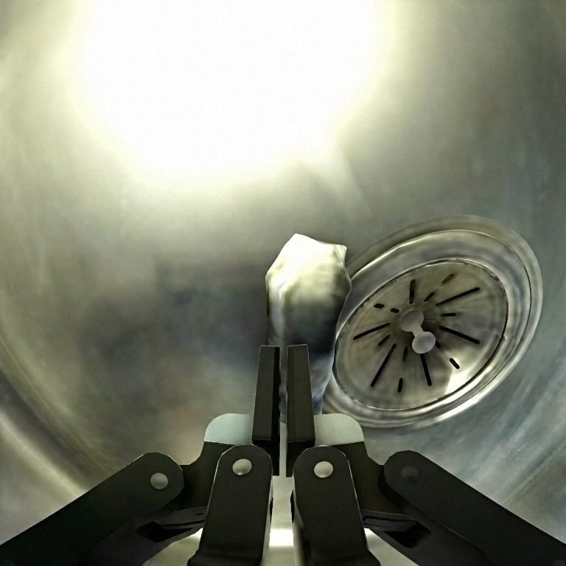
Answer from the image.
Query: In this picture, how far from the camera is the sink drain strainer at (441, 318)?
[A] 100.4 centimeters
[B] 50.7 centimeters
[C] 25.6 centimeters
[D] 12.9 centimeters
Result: [D]
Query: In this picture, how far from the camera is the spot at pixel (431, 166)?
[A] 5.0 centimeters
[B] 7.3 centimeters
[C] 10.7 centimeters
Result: [B]
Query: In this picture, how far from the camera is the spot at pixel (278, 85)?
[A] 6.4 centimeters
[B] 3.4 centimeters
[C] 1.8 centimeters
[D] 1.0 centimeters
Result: [A]
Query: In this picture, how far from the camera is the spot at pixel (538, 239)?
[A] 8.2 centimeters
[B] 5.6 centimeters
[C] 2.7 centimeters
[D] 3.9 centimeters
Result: [A]
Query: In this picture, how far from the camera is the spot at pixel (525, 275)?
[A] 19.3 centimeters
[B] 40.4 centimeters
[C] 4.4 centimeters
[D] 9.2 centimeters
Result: [D]
